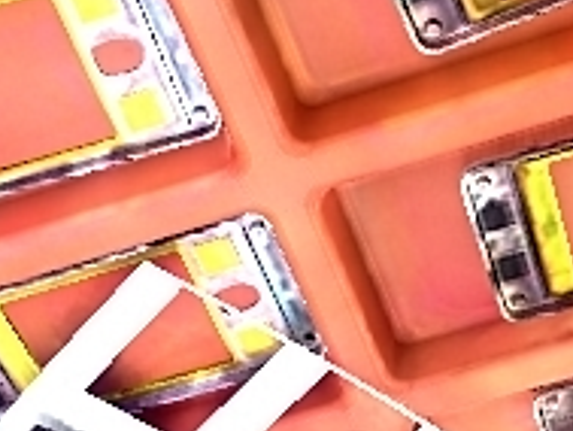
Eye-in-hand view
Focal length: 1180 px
Prompt: Depth estimate for the surface at x=83, y=89, please.
Response: 26.9cm.

Prompt: depth from camera for the surface at x=31, y=86
Response: Roughly 26.8cm from the viewpoint.

Prompt: How far does the camera sit from the surface at x=359, y=341?
Response: The surface at x=359, y=341 sits about 29.1cm away.

Prompt: Checking: how far is the surface at x=228, y=92 from my camera right now?
Response: Roughly 25.2cm.

